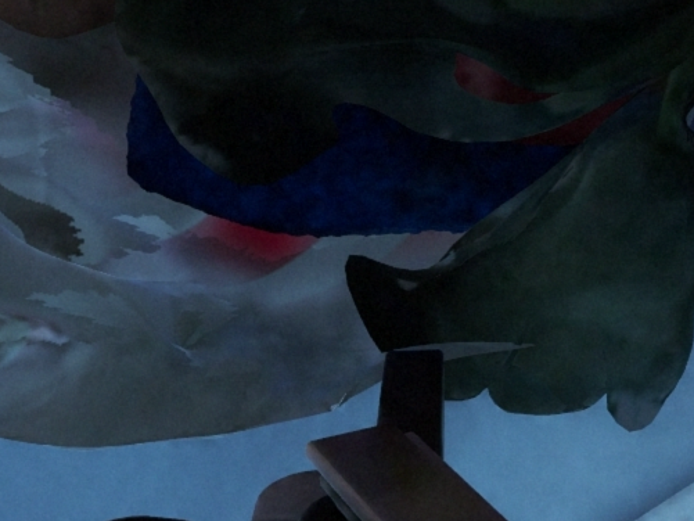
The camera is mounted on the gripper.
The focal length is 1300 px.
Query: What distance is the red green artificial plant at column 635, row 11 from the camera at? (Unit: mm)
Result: 205 mm
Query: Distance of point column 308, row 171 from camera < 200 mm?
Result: no
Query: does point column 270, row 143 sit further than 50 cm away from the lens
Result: no
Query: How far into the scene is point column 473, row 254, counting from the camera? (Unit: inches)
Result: 8.8 in
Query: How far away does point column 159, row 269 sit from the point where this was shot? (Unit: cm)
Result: 26.4 cm
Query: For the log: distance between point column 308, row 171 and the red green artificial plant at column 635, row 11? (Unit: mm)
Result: 84 mm
